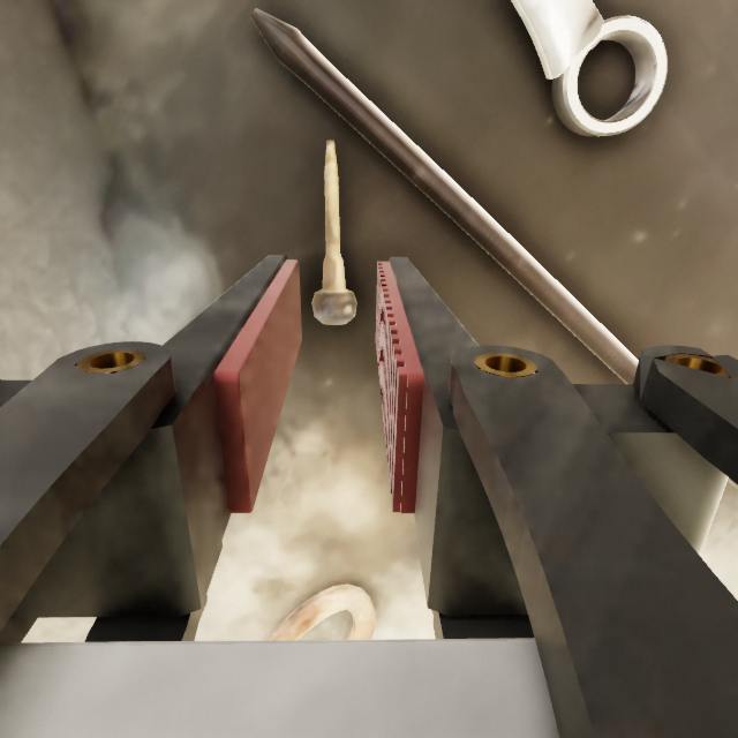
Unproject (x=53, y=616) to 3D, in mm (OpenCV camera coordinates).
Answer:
(-34, 27, 54)

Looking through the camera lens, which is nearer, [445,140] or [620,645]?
[620,645]

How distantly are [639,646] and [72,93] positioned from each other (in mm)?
161

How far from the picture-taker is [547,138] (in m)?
0.136

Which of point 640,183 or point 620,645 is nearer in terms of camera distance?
point 620,645

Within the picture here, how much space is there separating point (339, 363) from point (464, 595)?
112 mm

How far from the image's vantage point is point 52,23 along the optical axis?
0.401 feet

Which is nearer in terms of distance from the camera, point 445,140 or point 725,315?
point 445,140

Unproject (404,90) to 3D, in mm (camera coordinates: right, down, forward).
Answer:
(9, -73, 130)

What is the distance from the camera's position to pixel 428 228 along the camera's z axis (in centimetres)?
14.5

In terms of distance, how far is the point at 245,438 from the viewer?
64mm

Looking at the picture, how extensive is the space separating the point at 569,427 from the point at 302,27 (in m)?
0.128

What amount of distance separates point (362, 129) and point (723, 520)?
0.194 metres

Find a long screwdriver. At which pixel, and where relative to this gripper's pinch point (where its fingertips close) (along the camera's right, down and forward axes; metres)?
[582,322], offset (0.069, 0.003, 0.018)

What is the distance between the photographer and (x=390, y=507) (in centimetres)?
18.5

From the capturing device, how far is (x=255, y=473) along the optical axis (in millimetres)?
71

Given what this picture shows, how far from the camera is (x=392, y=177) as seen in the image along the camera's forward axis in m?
0.139

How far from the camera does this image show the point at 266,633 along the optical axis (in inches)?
8.28

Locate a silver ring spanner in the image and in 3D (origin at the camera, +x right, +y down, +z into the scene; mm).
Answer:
[560,43], at (45, -77, 118)
